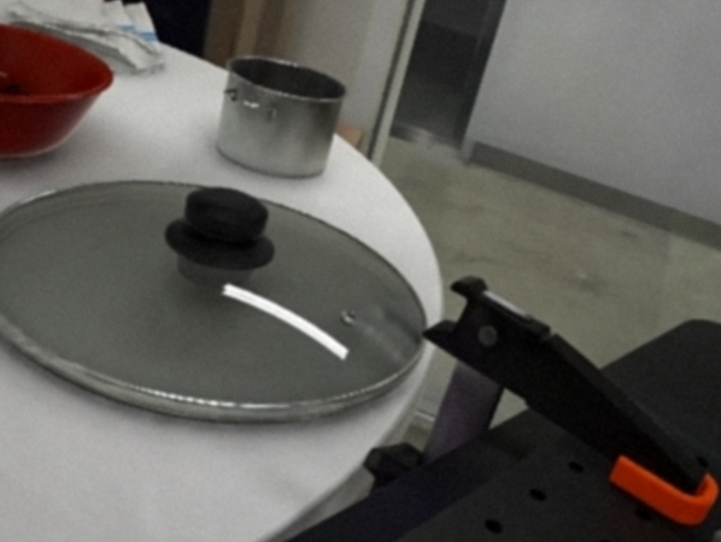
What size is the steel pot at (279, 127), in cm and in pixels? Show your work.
True size: about 8.7 cm
Edge pixels: (222, 105), (334, 133)
Size in the image = sqrt((334 - 222)^2 + (133 - 105)^2) = 115 px
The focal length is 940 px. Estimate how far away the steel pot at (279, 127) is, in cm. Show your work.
Depth = focal length * true size / size in the image = 940 * 8.7 / 115 = 71.1 cm
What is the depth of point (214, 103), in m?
0.838
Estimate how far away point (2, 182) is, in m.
0.586
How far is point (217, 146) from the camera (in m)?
0.725
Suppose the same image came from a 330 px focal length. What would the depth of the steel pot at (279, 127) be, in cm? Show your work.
Depth = focal length * true size / size in the image = 330 * 8.7 / 115 = 25.0 cm
